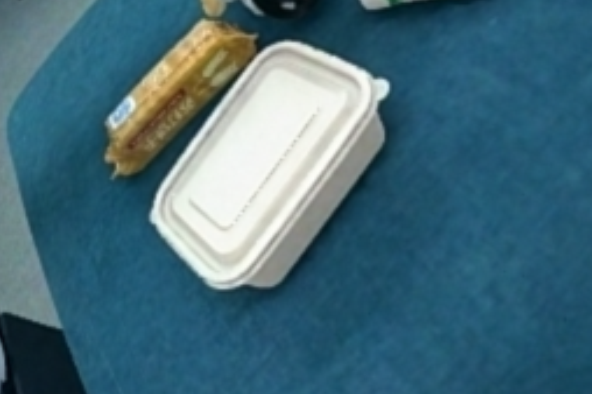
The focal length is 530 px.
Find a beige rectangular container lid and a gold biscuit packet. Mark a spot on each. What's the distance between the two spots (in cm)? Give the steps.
Beige rectangular container lid: pixel (257, 148), depth ≈ 37.8 cm
Gold biscuit packet: pixel (157, 96), depth ≈ 49.1 cm
Offset across the image ≈ 11.9 cm
Depth offset = 49.1 − 37.8 = 11.3 cm
Straight-line distance = √(offset across the image² + depth offset²) = √(11.9² + 11.3²) = 16.4 cm
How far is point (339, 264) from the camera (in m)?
0.376
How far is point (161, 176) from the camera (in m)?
0.518
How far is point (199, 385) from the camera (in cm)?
39.5
